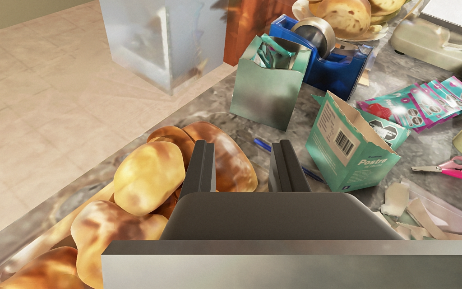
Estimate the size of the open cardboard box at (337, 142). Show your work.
Real span ≈ 14.4 cm
Edge pixels: (315, 119), (376, 185)
Span in pixels = √((376 − 315)² + (185 − 119)²) = 90 px
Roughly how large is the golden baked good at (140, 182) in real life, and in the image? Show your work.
Real span ≈ 10.0 cm
Edge pixels: (118, 205), (177, 146)
Span in pixels = √((177 − 118)² + (205 − 146)²) = 83 px
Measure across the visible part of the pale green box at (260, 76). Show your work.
Real span ≈ 10.8 cm
Edge pixels: (237, 69), (299, 90)
Span in pixels = √((299 − 237)² + (90 − 69)²) = 65 px
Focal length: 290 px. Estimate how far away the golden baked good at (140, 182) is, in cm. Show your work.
Depth = focal length × real span / span in pixels = 290 × 10.0 / 83 = 34.9 cm
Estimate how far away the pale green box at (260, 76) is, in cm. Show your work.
Depth = focal length × real span / span in pixels = 290 × 10.8 / 65 = 48.2 cm
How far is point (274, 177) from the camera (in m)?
0.11
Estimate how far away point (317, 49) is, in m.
0.62
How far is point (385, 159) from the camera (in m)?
0.41
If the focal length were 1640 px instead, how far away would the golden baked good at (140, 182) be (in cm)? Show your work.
Depth = focal length × real span / span in pixels = 1640 × 10.0 / 83 = 197.6 cm
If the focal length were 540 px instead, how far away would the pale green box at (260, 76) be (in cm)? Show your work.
Depth = focal length × real span / span in pixels = 540 × 10.8 / 65 = 89.7 cm
